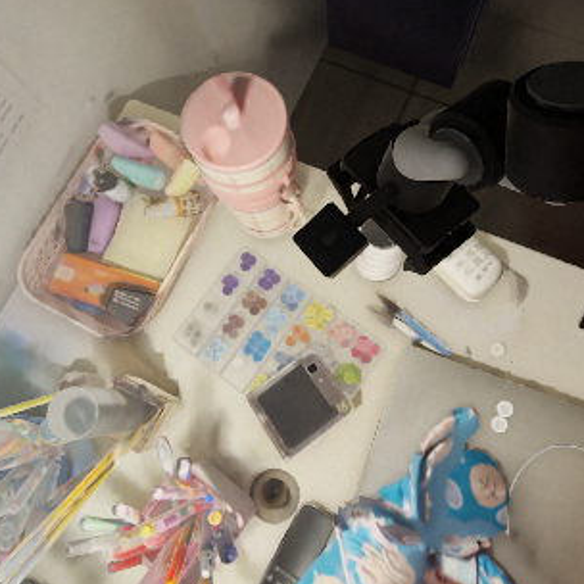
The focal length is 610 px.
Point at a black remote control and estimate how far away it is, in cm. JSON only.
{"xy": [317, 531], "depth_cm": 58.7}
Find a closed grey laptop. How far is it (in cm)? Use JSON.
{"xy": [556, 544], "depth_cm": 56.8}
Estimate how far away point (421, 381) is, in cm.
61.5
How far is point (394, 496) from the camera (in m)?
0.576
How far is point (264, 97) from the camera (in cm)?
48.6
